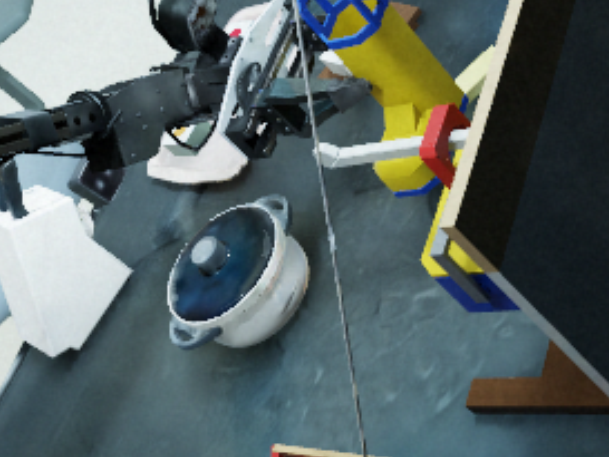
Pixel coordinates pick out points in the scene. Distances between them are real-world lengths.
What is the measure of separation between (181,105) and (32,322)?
270 mm

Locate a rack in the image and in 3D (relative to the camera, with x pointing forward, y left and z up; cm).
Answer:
(558, 230), at (76.4, -15.1, -0.1)

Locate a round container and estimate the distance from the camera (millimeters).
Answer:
(264,295), 1053 millimeters

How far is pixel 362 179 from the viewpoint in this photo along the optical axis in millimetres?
1131

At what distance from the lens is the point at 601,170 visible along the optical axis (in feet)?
2.651

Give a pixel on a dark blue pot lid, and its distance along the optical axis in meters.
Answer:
(244, 255), 1.063 meters

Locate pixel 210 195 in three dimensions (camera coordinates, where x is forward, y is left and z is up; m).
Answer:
(1.262, 0.089, 0.032)

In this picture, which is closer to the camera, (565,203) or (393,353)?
(565,203)

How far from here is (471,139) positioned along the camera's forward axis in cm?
71.4

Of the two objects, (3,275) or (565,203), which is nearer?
(565,203)

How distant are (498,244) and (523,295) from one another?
0.119 feet

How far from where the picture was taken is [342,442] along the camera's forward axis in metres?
0.972

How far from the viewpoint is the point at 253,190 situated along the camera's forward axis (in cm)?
122.3

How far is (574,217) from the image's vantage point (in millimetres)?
779

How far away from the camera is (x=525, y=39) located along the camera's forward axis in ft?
2.472

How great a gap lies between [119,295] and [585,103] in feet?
1.960

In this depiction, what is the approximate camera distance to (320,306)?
1.072m

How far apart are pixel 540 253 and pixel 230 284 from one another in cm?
36.5

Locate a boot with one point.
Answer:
(355, 43)

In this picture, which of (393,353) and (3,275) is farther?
(3,275)

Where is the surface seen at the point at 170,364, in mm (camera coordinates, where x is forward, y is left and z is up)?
(1153, 116, -119)
